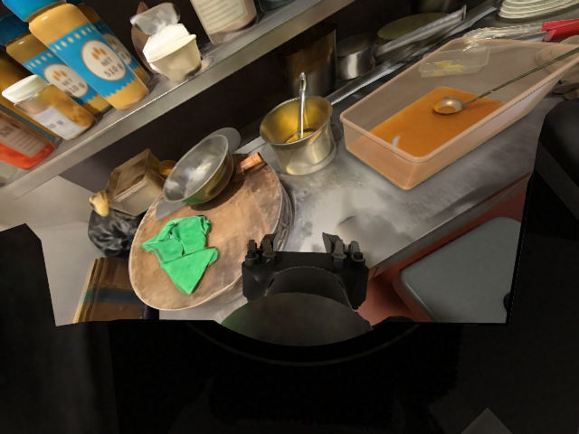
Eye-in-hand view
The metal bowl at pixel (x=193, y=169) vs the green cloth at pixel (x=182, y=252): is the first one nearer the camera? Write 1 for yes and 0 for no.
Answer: 0
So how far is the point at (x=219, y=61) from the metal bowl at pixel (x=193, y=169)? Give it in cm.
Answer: 26.2 centimeters
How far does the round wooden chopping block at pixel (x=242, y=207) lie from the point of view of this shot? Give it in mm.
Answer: 396 millimeters
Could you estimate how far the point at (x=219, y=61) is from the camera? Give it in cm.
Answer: 36.6 centimeters
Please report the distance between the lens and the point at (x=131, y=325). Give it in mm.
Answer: 14 millimeters
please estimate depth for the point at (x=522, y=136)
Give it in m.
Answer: 0.364 meters
